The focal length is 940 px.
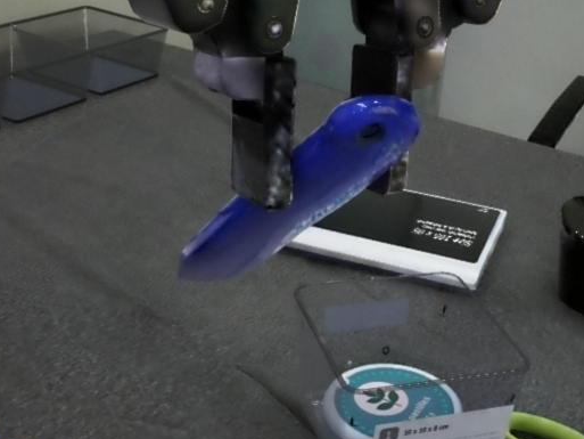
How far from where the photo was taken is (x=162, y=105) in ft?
3.223

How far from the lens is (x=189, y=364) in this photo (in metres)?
0.579

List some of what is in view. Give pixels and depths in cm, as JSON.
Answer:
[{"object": "blue box cutter", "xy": [325, 173], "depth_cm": 23.9}, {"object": "clear compartment tray", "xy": [72, 56], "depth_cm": 92.6}]

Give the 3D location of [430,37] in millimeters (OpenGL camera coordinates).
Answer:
(37, 48, -247)

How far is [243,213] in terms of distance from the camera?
26.3 centimetres

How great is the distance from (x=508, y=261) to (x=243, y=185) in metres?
0.507

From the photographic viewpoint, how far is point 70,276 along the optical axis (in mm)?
667

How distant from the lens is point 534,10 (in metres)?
2.124

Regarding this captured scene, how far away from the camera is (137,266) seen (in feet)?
2.244

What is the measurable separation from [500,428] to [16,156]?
1.746 feet

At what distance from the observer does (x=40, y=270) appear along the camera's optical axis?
2.199 feet

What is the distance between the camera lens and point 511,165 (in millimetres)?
896

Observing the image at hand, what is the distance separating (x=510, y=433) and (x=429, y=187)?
1.114 ft

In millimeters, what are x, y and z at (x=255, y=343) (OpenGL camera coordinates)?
(-23, -80, -604)
